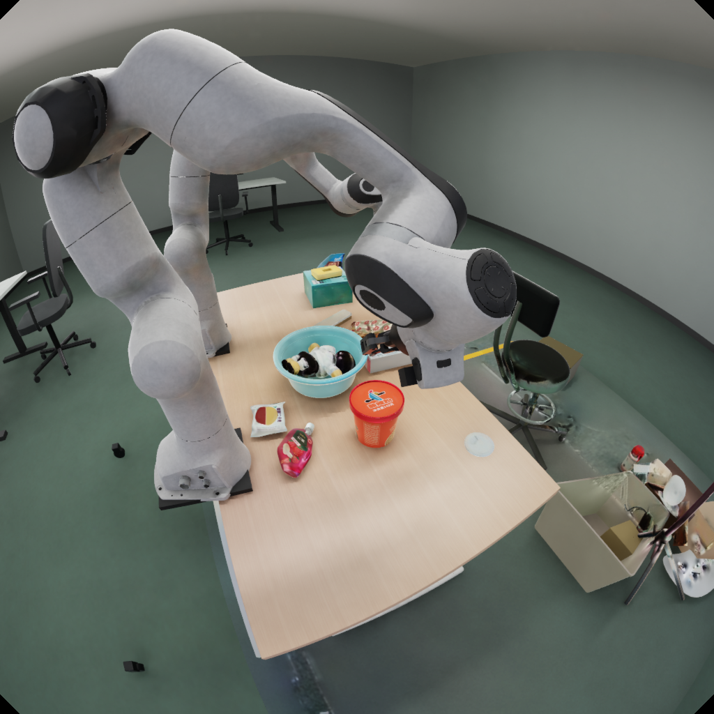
less depth (the swivel chair @ [536, 307] vs the pink pouch @ [290, 447]): the pink pouch
point [452, 258] distance to camera: 30.0 centimetres
depth reading for the white snack packet @ [269, 424]: 74.0 centimetres
